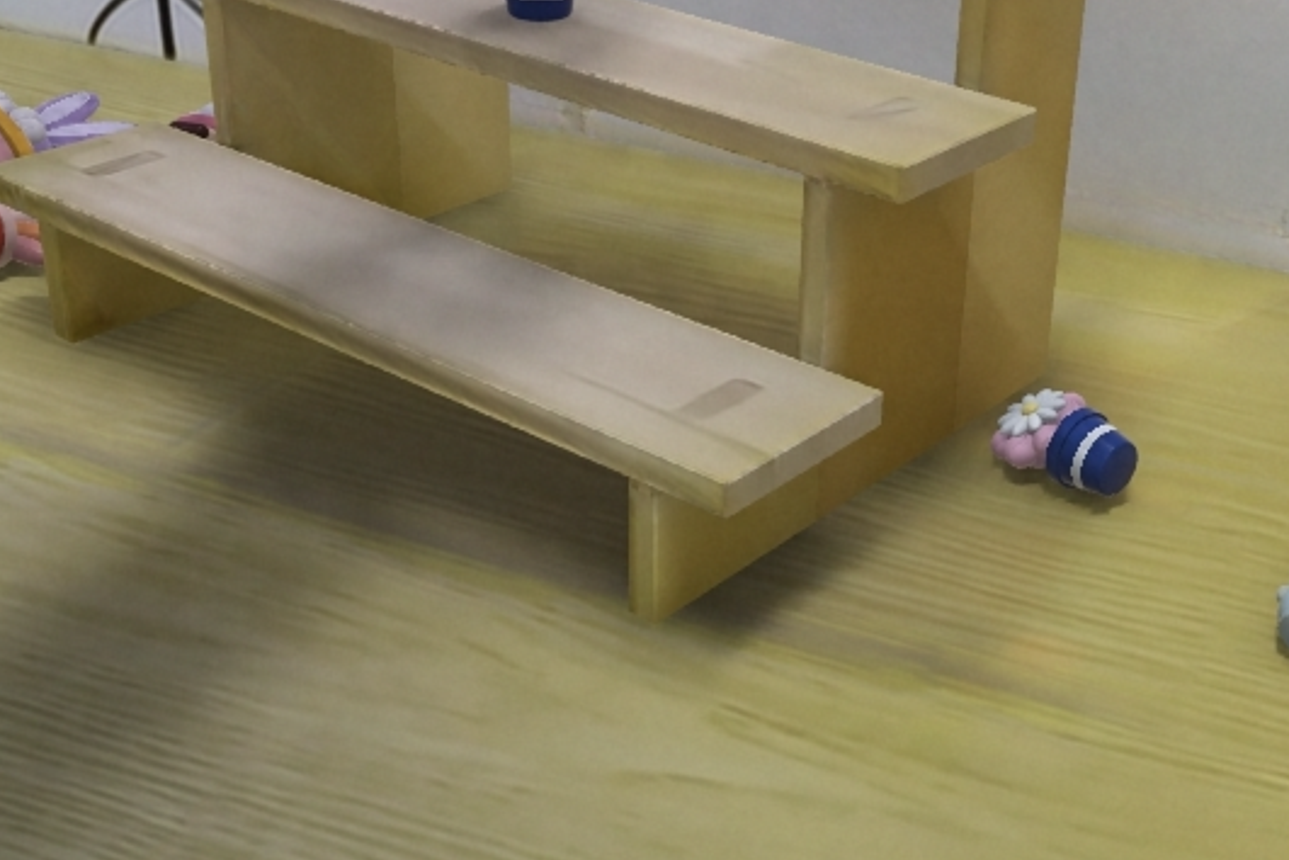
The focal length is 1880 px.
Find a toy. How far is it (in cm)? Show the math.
Position in the image: (1052, 436)
Edges: (1007, 415), (1135, 466)
Apparent size = √((1135 - 1007)² + (466 - 415)²) = 138 px
Real size ≈ 4.0 cm
Distance from the camera = focal length × real size / apparent size = 1880 × 4.0 / 138 = 54.5 cm
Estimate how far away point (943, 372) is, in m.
0.538
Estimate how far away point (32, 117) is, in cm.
64.7
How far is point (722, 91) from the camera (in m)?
0.487
